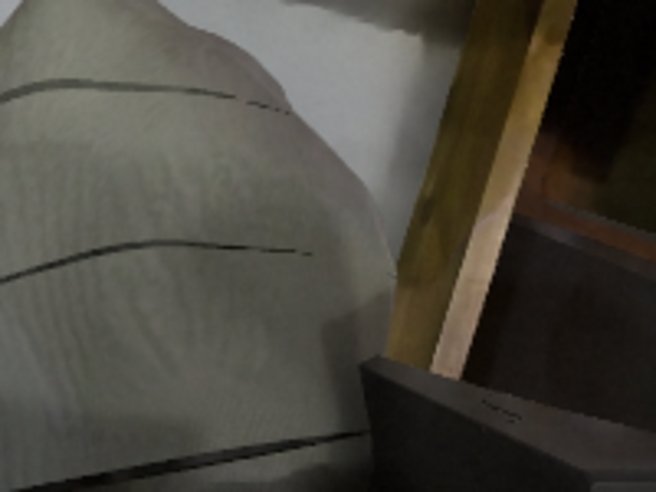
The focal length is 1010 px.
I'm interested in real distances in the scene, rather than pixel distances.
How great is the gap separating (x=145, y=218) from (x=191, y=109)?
23mm

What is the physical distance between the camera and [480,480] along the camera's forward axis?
0.383 feet

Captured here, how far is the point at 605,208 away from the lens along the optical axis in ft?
1.929

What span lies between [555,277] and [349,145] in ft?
0.291

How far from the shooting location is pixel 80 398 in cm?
12.6

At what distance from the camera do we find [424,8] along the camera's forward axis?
39.4 cm

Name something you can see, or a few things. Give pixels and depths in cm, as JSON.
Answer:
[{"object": "grey ribbed cloth", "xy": [155, 355], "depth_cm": 12.3}]

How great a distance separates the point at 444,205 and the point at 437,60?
0.063 m

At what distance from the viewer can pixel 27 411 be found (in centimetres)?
12.9

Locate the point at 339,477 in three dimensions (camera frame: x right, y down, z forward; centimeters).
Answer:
(0.1, 3.1, 14.3)

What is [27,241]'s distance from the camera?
12.6 centimetres

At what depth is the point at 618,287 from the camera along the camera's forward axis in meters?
0.331

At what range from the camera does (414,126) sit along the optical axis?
1.318ft

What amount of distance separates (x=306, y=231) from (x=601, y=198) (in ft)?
1.538

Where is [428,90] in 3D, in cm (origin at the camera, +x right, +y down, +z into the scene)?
(3.8, -6.1, 40.0)
